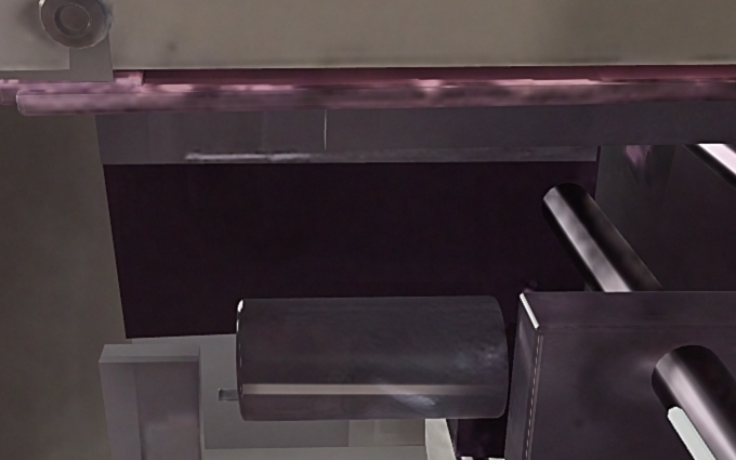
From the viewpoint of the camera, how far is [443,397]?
60.9cm

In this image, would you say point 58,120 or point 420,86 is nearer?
point 420,86

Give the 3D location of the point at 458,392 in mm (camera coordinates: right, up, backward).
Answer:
(55, -100, -607)

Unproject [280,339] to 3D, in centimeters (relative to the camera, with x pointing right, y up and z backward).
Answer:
(-5.4, -6.7, -60.0)

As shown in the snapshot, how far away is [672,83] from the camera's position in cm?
15.2

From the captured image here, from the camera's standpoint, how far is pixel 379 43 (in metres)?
0.144

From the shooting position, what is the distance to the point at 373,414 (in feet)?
2.024

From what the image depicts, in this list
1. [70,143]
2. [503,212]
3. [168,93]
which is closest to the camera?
[168,93]

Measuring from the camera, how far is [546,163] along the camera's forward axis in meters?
0.674

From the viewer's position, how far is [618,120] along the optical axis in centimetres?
60.3

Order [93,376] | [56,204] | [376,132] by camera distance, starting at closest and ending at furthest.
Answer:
[376,132]
[56,204]
[93,376]

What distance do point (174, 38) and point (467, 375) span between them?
1.596 feet

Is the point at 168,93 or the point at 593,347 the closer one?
the point at 168,93

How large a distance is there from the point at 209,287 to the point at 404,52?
0.567 m

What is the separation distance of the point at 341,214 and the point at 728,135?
254 mm

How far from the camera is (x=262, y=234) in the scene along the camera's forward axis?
2.238 feet

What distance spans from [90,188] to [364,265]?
543mm

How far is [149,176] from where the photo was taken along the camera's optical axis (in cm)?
66.1

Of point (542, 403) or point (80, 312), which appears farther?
point (80, 312)

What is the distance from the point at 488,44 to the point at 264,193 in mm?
531

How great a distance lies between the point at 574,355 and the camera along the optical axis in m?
0.474

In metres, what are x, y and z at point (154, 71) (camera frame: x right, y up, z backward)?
(-0.033, 0.024, -0.147)

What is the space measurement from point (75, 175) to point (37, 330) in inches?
8.69
